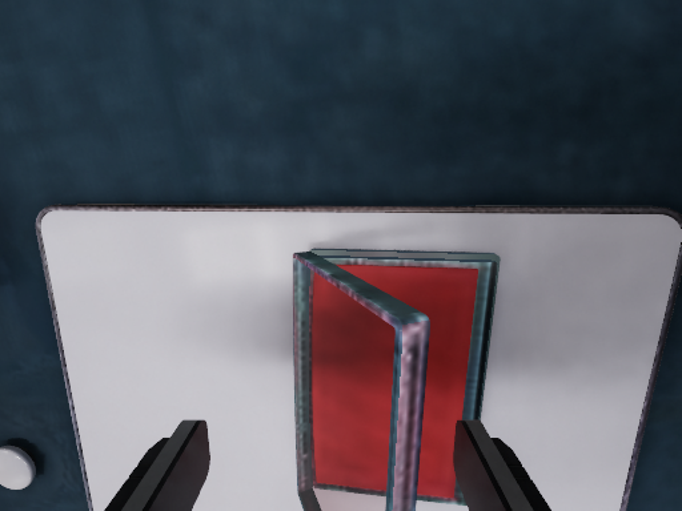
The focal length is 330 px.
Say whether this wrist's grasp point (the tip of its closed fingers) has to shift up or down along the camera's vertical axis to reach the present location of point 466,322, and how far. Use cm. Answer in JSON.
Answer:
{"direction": "up", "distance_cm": 3.5}

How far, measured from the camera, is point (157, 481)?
0.086m

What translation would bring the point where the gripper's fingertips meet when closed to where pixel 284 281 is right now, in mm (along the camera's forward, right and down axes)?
(35, -23, -51)

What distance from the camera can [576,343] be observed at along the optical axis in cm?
14.5

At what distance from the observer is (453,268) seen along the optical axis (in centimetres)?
13.5

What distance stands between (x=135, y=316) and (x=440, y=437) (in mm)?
161

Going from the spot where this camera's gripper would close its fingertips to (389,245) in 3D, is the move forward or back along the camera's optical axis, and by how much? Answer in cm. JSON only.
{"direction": "forward", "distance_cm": 2.6}

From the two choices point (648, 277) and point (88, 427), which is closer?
point (648, 277)

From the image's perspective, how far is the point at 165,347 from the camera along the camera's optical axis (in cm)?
17.0

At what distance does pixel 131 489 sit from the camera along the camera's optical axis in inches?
3.49

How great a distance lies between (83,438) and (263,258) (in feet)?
0.516

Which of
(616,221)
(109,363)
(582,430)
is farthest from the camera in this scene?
(109,363)

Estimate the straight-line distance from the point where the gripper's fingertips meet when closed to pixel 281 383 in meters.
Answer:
0.055

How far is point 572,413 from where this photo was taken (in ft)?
0.500

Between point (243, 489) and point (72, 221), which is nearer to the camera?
point (72, 221)

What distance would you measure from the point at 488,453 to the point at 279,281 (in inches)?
4.08

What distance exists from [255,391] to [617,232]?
0.179 m

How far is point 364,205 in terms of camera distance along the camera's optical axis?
0.144m

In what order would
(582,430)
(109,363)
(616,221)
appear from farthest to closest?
(109,363) → (582,430) → (616,221)

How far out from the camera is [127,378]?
0.177 meters

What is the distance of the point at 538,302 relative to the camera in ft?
0.470

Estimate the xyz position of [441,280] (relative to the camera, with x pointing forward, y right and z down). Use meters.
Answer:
(0.137, 0.042, 0.010)

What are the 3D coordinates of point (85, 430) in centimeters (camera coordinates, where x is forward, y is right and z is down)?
(18.9, -14.6, 10.0)

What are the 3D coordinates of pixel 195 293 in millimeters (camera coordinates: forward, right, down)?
(162, -72, 19)

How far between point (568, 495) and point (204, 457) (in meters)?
0.173

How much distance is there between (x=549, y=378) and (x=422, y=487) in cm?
7.9

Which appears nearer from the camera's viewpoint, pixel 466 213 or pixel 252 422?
pixel 466 213
